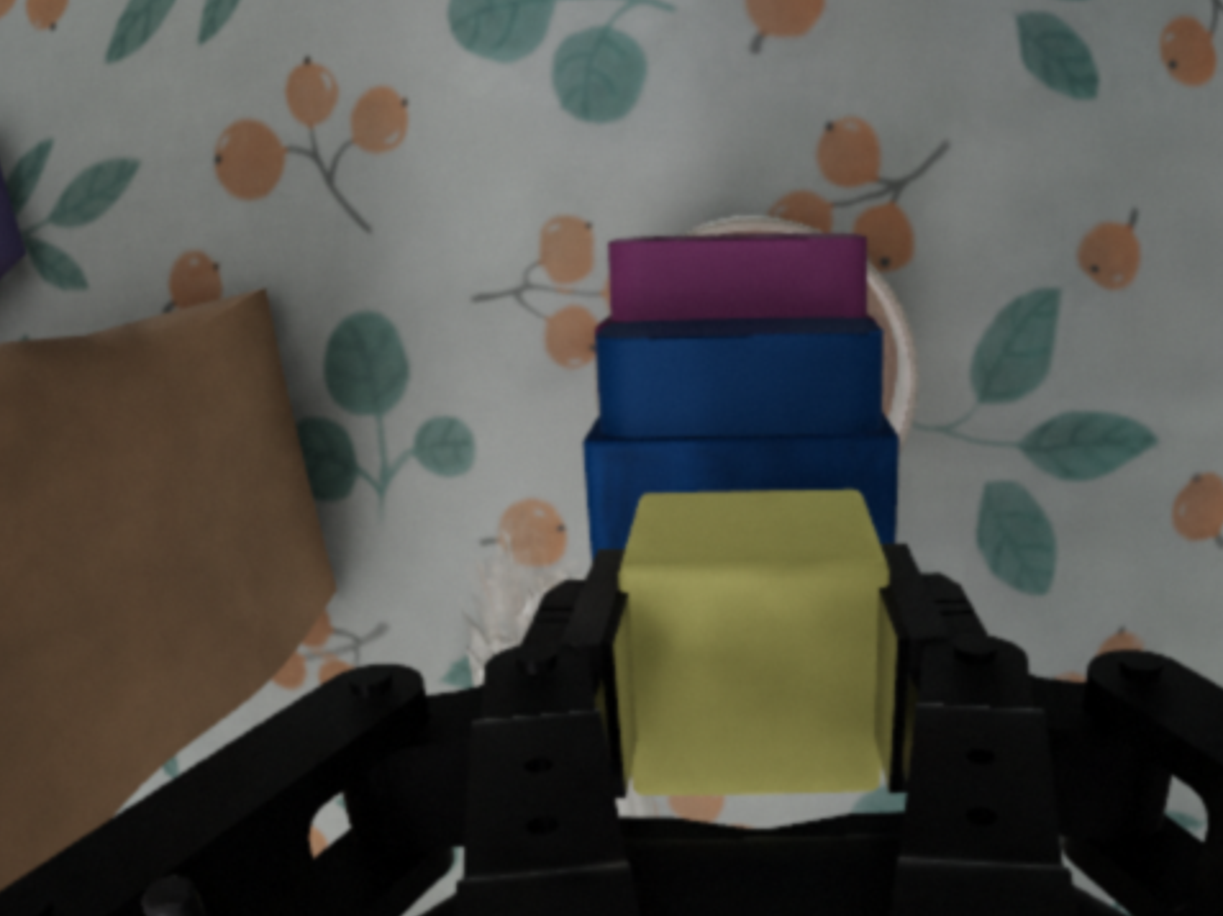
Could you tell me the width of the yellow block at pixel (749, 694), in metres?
approximately 0.033 m
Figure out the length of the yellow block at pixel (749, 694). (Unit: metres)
approximately 0.047 m
